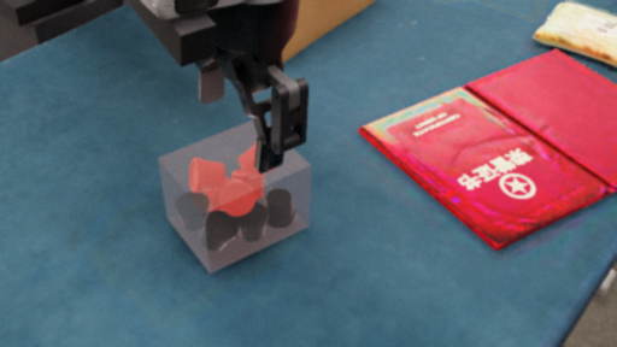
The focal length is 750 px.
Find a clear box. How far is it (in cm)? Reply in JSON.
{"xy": [210, 207], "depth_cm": 62.2}
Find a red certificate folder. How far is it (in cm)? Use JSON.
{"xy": [551, 122], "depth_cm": 84.2}
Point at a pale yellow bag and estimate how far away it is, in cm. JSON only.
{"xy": [579, 21], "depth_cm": 96.6}
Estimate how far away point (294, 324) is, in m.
0.628
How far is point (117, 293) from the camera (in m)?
0.649
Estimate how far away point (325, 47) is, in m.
0.962
